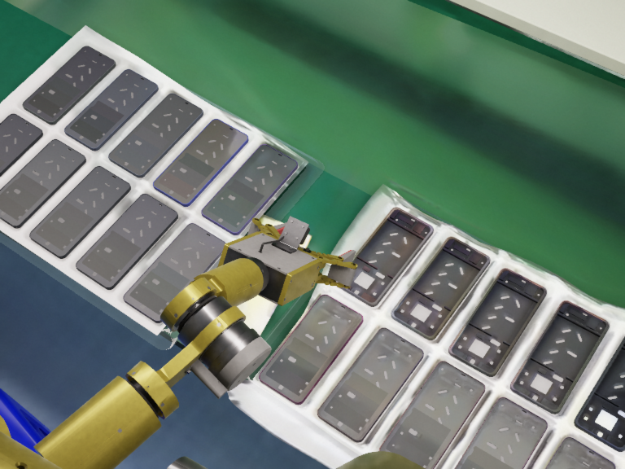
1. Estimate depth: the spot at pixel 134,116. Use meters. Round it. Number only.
1.7
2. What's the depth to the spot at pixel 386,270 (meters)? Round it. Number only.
1.5
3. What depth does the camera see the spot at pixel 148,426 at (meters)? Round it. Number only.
1.0
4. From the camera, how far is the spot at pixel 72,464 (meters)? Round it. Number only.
0.9
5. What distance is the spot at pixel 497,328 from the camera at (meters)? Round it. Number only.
1.4
